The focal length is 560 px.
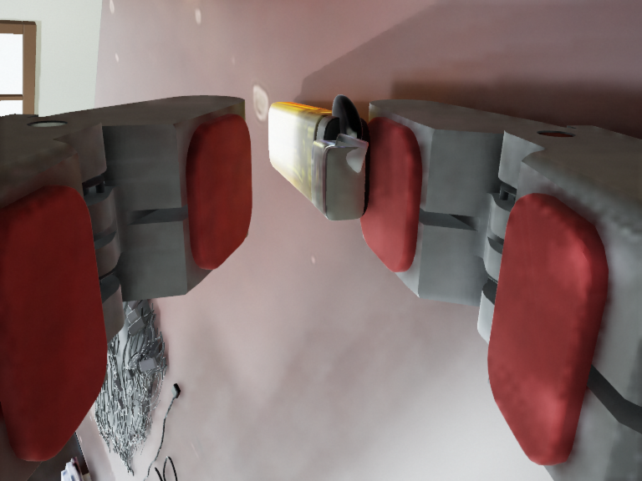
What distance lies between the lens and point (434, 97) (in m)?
0.15

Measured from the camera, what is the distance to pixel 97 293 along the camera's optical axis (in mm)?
76

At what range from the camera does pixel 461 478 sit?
0.550 feet

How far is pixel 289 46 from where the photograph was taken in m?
0.20

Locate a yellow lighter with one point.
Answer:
(333, 147)

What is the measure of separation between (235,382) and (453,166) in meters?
0.22

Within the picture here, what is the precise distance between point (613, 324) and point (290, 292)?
178 mm

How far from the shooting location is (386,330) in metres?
0.18

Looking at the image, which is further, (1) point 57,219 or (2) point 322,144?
(2) point 322,144

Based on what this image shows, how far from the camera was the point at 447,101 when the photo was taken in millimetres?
147

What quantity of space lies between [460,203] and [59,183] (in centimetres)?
6.8

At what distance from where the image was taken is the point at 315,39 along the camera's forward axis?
0.610 feet

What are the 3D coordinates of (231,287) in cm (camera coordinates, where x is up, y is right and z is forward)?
(-2.3, -4.4, 27.1)

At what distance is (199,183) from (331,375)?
0.13 meters

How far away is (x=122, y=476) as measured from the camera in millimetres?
537

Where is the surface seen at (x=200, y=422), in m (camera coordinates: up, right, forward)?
(-0.111, -0.073, 0.339)

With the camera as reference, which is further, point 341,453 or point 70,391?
point 341,453

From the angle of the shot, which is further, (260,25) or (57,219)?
(260,25)
